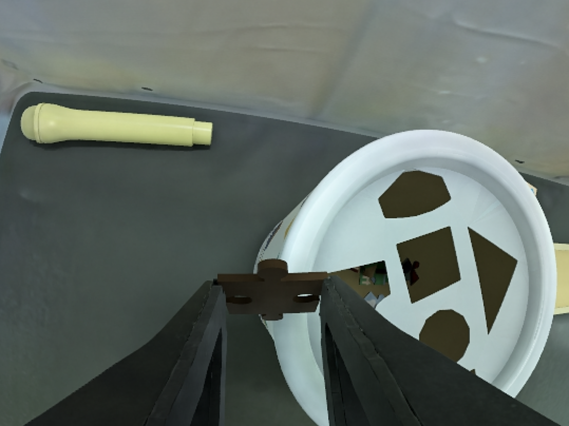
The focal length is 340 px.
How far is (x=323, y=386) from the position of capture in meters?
0.143

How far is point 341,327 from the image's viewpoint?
0.070m

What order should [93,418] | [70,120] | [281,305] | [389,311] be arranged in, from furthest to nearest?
[70,120]
[389,311]
[281,305]
[93,418]

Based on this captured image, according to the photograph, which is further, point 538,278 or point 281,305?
point 538,278

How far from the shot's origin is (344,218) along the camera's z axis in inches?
6.62

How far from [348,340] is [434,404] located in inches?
0.99

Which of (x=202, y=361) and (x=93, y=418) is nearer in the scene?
(x=93, y=418)

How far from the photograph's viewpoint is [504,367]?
0.168 metres

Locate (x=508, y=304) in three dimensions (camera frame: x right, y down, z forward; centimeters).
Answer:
(13.6, 5.8, 17.3)

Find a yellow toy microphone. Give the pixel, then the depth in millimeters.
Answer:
[100,124], 326 millimeters

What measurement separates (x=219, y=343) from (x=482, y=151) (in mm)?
168

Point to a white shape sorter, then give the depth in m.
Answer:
[496, 192], 0.178 m

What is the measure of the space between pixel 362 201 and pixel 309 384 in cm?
9.2

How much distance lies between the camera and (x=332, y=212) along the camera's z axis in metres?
0.153

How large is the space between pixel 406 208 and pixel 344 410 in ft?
0.856

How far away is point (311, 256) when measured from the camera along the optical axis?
0.490 feet

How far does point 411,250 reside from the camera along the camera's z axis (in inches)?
14.06

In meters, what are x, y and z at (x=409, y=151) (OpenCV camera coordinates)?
(0.063, -0.030, 0.162)

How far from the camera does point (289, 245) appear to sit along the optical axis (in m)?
0.149
